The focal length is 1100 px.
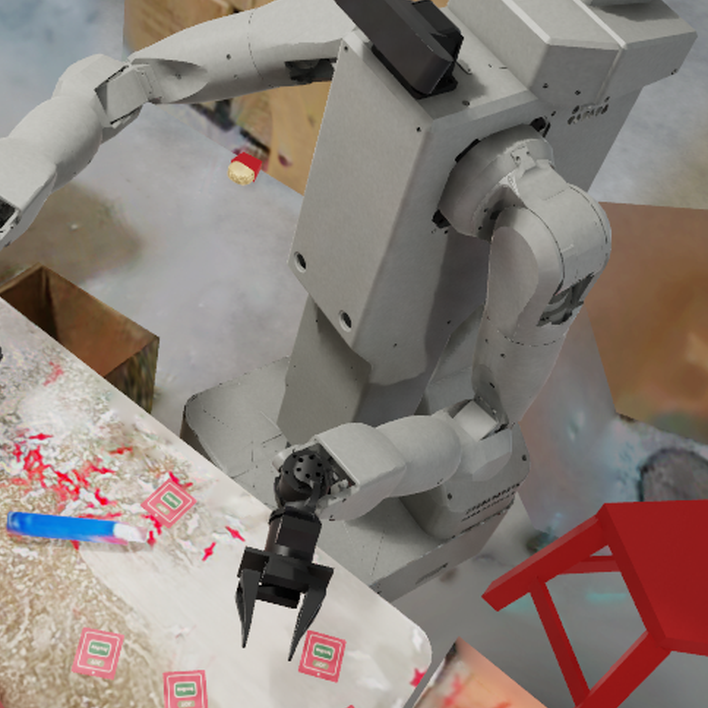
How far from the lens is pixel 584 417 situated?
2.17m

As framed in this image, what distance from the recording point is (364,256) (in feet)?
4.79

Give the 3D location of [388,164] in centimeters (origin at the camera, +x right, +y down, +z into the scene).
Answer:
(4.1, -22.9, 134.2)

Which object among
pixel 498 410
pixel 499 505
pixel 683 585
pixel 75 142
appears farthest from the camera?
pixel 499 505

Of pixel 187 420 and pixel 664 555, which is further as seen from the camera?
pixel 187 420

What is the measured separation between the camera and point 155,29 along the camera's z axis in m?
2.79

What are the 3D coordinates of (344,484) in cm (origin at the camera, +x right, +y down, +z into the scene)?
(-1.1, 15.6, 131.7)

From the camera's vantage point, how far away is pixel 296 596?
1.24 meters

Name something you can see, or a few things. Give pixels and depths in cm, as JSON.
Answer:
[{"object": "red tag", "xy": [179, 692], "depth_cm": 127.5}]

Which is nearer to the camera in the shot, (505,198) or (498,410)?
(505,198)

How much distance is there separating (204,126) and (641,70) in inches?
69.32

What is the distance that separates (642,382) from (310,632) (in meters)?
0.99

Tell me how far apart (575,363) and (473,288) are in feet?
1.96

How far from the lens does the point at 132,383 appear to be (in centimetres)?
206.1

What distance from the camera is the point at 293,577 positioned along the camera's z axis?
1.21 m

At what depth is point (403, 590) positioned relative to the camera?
2.15 metres

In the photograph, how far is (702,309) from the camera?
2.16 meters

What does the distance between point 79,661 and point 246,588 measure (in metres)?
0.24
